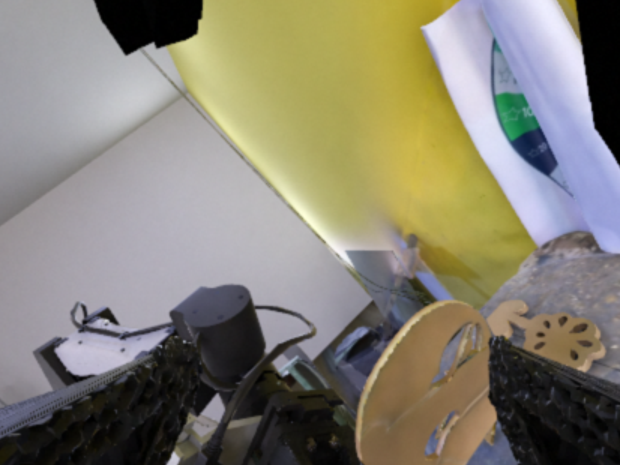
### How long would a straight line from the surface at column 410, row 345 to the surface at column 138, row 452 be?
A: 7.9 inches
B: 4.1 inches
B

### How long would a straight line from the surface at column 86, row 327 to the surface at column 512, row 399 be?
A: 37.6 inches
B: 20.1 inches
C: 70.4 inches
B

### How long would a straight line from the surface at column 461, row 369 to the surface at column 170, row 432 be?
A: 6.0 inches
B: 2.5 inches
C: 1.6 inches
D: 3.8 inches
A

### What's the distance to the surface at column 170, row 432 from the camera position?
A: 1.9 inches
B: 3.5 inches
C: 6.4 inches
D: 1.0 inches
B

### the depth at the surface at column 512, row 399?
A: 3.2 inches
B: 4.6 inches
A

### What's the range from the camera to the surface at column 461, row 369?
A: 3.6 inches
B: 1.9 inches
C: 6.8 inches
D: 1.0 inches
C

